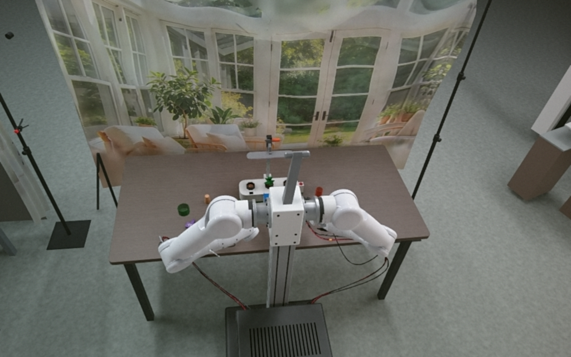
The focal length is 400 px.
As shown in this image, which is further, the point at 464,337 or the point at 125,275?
the point at 125,275

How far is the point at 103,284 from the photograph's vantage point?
8.398ft

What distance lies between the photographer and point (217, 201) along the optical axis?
1413mm

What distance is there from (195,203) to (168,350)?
0.895m

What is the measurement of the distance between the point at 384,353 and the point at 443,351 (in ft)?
1.185

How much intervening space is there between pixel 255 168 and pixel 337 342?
114.9 centimetres

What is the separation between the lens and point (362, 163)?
7.935ft

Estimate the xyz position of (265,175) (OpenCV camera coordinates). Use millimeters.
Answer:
(-112, -17, 2205)

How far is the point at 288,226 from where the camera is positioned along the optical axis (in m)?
1.426

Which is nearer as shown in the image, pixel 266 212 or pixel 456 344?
pixel 266 212

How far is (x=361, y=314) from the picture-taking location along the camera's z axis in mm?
2522

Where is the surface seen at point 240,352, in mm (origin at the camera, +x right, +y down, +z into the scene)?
(-188, 732, 1675)

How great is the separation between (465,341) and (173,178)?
6.564ft

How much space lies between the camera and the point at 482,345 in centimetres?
242.5

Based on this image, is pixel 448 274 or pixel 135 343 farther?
pixel 448 274

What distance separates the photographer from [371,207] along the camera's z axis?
2.172 meters

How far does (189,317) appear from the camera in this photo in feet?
8.013
